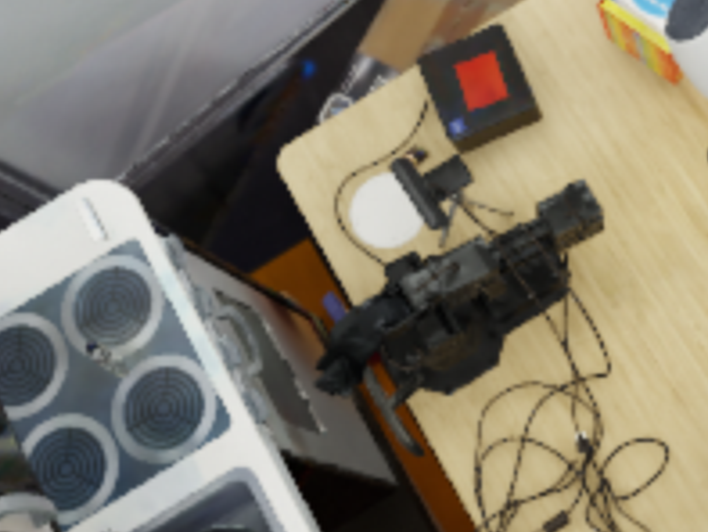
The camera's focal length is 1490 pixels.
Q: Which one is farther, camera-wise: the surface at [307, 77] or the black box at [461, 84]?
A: surface at [307, 77]
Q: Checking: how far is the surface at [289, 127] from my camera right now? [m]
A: 2.73
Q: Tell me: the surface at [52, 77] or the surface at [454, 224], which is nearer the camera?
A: surface at [454, 224]
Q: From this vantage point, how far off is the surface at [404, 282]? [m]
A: 1.58
